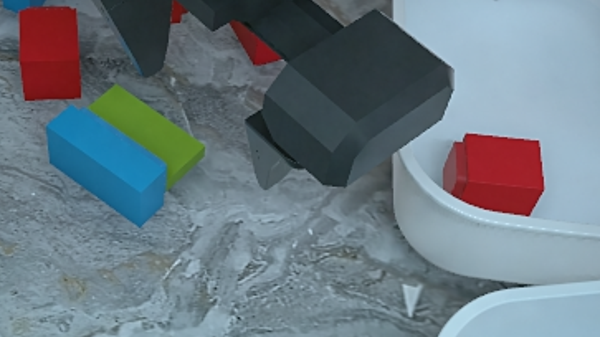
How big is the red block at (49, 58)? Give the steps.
Physical span ≈ 5.0 cm
Opposite edges: (48, 6), (51, 98)
Span in the image = sqrt((51 - 48)^2 + (98 - 6)^2) = 92 px
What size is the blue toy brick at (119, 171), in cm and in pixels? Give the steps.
Physical span ≈ 7.1 cm
Opposite edges: (50, 122), (163, 202)
Span in the image = sqrt((163 - 50)^2 + (202 - 122)^2) = 138 px
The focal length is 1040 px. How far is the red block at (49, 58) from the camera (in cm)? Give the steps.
Depth = focal length * physical span / span in the image = 1040 * 5.0 / 92 = 56.5 cm
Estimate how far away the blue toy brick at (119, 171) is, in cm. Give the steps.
Depth = focal length * physical span / span in the image = 1040 * 7.1 / 138 = 53.5 cm
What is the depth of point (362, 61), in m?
0.356
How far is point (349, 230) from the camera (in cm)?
54.2
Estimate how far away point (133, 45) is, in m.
0.457
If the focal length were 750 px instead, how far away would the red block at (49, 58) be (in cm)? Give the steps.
Depth = focal length * physical span / span in the image = 750 * 5.0 / 92 = 40.8 cm
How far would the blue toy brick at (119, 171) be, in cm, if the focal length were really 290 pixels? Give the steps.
Depth = focal length * physical span / span in the image = 290 * 7.1 / 138 = 14.9 cm
